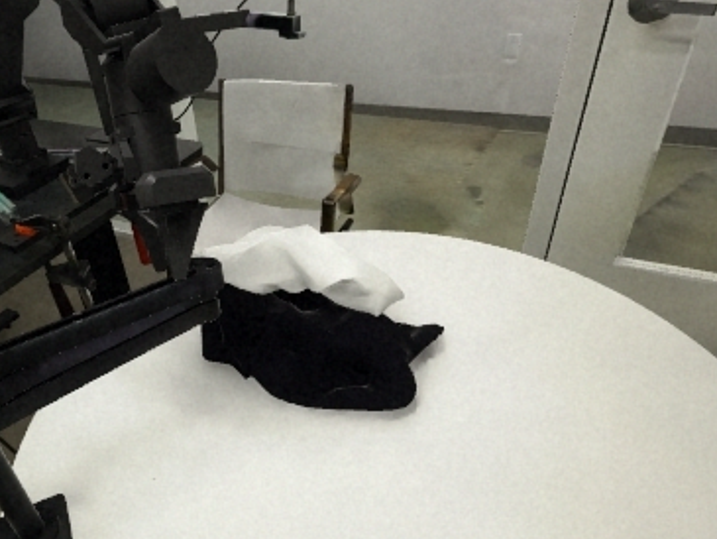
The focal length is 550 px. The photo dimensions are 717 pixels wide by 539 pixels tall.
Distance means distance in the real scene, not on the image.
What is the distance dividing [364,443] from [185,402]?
0.780 feet

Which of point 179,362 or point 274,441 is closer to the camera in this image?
point 274,441

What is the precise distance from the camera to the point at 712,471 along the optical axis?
0.662 m

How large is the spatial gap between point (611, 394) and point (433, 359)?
0.210 m

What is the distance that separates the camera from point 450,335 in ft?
2.704

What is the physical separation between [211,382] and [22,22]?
1.759ft

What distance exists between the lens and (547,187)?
1.621m

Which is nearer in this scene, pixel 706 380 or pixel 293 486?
pixel 293 486

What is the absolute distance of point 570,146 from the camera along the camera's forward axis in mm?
1542

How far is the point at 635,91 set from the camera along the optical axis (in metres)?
1.431

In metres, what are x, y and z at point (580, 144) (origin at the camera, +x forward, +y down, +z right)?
(1.533, -0.311, 0.531)

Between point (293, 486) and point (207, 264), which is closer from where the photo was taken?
point (207, 264)

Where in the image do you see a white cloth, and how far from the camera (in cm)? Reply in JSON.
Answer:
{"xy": [315, 252], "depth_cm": 74.8}

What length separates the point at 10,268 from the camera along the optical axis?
701mm

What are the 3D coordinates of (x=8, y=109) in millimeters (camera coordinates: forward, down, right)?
(768, -249, -543)

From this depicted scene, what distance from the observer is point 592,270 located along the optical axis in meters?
1.713

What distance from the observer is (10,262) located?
71.2cm

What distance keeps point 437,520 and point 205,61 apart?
1.629ft
